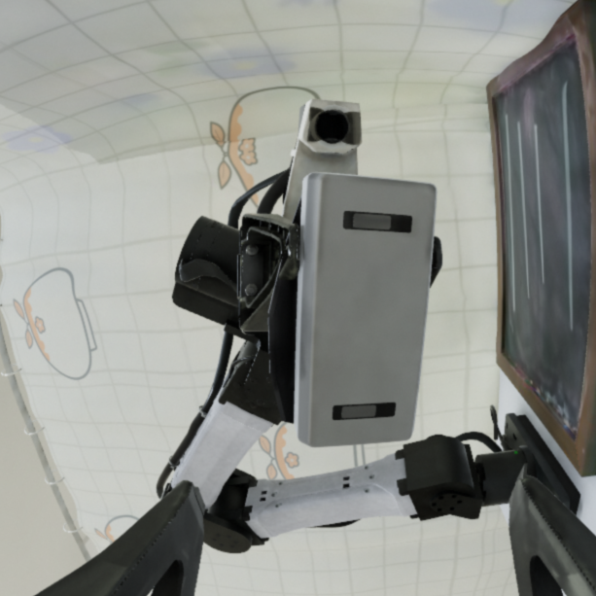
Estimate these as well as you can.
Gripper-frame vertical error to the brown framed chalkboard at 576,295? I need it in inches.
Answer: 2.7 down
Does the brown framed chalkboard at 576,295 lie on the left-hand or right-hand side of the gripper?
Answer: right
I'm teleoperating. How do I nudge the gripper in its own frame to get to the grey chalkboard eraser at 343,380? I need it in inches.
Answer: 0.2 to the left, 0.7 down and 2.8 forward
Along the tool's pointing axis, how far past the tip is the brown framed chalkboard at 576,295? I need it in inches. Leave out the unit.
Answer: 10.1
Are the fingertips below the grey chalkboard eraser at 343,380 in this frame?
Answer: yes
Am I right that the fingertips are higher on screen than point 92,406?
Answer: no
